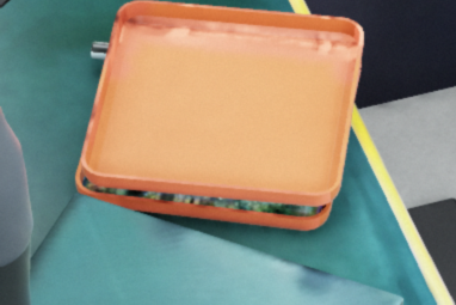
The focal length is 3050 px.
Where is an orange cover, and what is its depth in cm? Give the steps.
Pixel: (258, 89)
Opposite edges: (98, 90), (352, 114)
Span in pixels = sqrt((352 - 98)^2 + (114 - 90)^2) = 255 px
True span: about 12.9 cm
Depth = focal length * true span / span in pixels = 3050 * 12.9 / 255 = 154.3 cm
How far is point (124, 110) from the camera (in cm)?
153.6
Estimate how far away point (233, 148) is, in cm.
151.8
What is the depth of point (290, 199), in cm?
148.5
